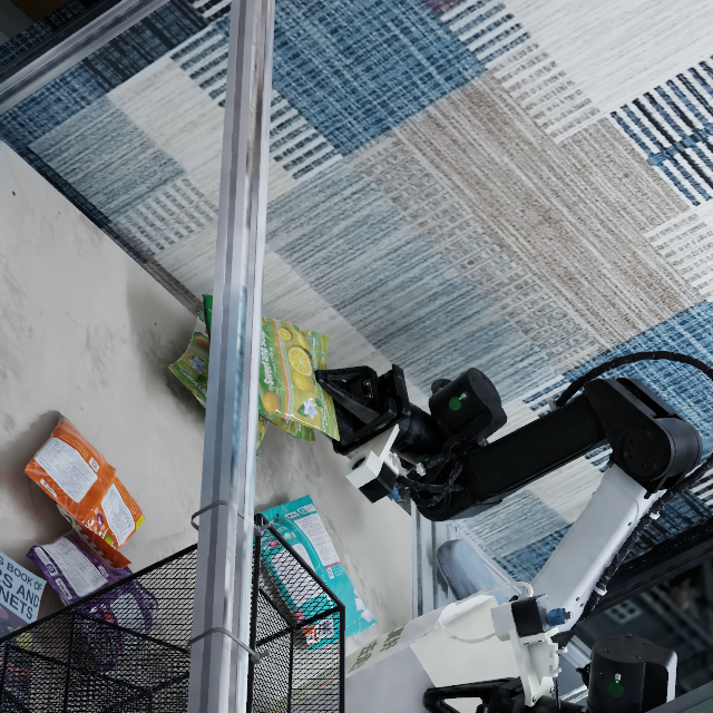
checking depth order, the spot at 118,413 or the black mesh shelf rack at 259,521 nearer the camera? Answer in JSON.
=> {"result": "black mesh shelf rack at 259,521"}
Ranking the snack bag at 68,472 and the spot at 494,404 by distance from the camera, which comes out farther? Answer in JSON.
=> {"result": "spot at 494,404"}
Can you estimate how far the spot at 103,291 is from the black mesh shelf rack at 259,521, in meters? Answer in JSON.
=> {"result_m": 0.80}
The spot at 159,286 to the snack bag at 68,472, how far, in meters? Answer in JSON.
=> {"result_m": 0.42}
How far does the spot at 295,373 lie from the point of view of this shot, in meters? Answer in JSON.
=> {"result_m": 2.81}
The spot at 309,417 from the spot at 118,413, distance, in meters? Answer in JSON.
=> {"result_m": 0.22}
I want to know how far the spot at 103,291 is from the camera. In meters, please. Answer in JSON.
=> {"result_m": 2.77}
